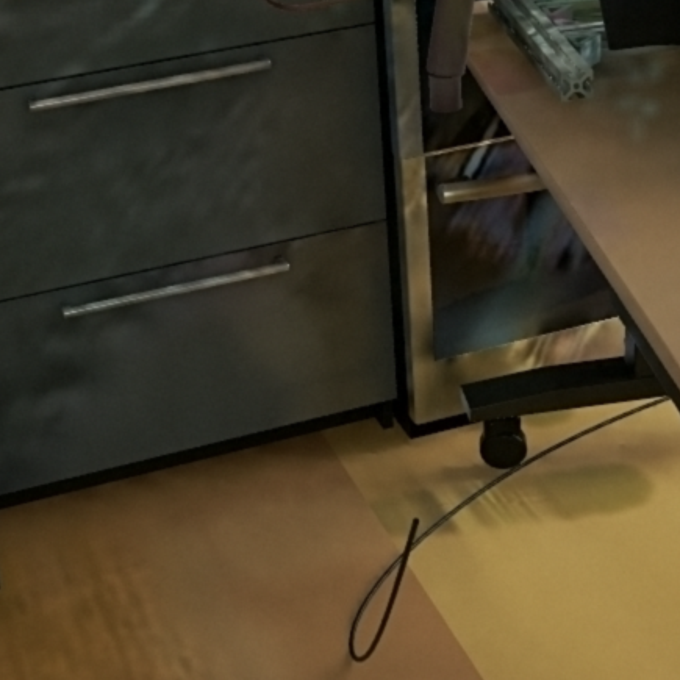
The counter drawer at pixel [279, 135] has a depth from the camera of two hundred eighteen centimetres.
The spot at [375, 530] has a depth from the camera of two hundred twenty-six centimetres.
The spot at [293, 313] appears at a camera distance of two hundred thirty-two centimetres.
